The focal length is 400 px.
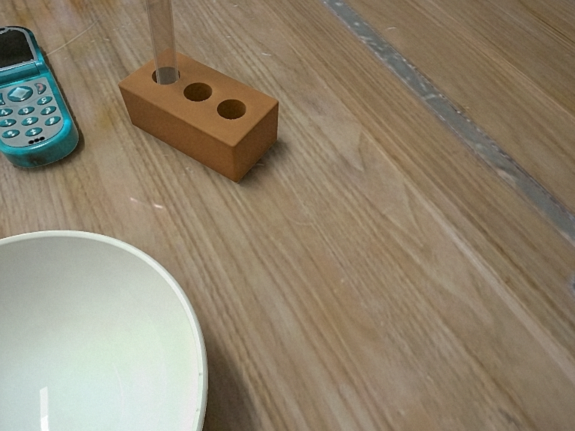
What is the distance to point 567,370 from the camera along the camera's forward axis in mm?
223

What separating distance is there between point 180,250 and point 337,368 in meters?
0.117

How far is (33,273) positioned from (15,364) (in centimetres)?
4.6

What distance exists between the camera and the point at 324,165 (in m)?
0.295

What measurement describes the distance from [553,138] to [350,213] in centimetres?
19.1

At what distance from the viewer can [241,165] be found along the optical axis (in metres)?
0.272

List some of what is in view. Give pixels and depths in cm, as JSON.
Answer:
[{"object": "clear test tube", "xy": [166, 38], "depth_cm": 25.7}, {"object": "orange brown block", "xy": [217, 117], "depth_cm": 26.2}]

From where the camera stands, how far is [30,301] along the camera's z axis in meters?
0.195

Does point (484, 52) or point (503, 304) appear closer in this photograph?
point (503, 304)

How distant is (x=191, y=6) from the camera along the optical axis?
0.398 m

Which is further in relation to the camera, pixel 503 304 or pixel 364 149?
pixel 364 149

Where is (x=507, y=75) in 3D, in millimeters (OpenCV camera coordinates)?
(201, -129, 366)

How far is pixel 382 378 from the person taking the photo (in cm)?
21.5

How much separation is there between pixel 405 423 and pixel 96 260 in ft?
0.570

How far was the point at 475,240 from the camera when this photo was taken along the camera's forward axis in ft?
0.874

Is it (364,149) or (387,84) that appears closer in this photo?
(364,149)

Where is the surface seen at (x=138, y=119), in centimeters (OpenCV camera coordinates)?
(-10.9, -7.1, 29.3)

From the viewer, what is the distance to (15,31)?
0.336 m
